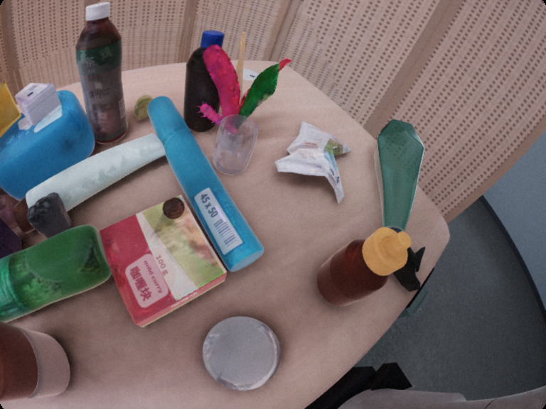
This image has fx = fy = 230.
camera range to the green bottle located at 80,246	147 millimetres.
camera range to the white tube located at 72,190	193 millimetres.
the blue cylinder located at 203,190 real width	42 millimetres.
